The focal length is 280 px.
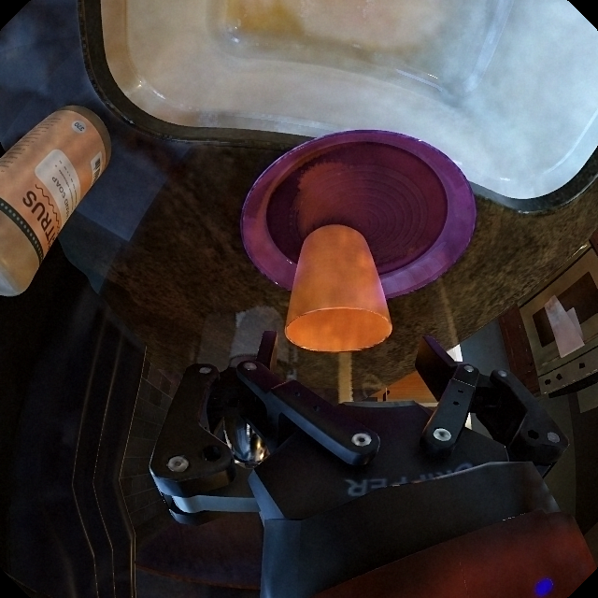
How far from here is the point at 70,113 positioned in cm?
10.5

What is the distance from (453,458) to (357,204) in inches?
7.07

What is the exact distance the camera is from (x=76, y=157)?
11.2cm

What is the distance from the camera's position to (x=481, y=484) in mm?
31

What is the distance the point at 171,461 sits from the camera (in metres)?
0.059

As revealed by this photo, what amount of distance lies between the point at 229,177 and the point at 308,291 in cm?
10.2

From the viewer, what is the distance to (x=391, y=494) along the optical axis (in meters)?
0.036

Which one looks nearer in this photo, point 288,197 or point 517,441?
point 517,441

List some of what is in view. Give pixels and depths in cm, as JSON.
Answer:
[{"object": "orange cup", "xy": [342, 258], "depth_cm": 18.7}, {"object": "purple plate", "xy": [396, 183], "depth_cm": 17.9}]

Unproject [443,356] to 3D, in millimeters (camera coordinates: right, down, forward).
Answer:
(76, 30, 130)

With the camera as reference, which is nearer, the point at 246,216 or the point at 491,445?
the point at 491,445

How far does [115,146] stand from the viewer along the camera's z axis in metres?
0.151

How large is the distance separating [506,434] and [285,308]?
28.5 centimetres

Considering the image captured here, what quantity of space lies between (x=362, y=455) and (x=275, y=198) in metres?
0.182

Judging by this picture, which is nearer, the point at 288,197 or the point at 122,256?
the point at 288,197

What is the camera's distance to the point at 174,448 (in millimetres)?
64

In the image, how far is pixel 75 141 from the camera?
108 millimetres

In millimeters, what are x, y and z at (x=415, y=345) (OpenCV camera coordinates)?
(200, 79, 443)
